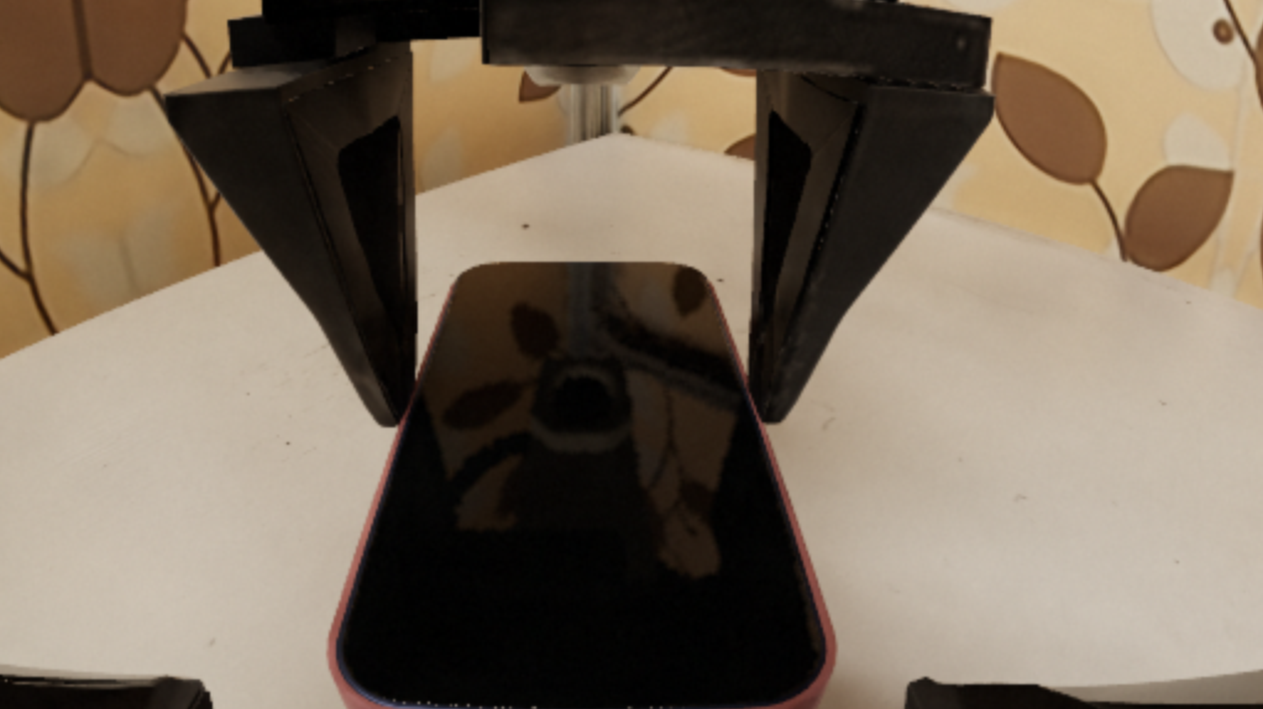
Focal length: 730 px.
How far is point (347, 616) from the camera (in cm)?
9.9
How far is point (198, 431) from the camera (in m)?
0.269
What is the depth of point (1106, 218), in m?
0.448
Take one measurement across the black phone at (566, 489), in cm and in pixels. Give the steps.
Physical size ~ 7.1 cm
Edges: (383, 489), (777, 489)
Size in pixels = 777 - 383 = 394 px
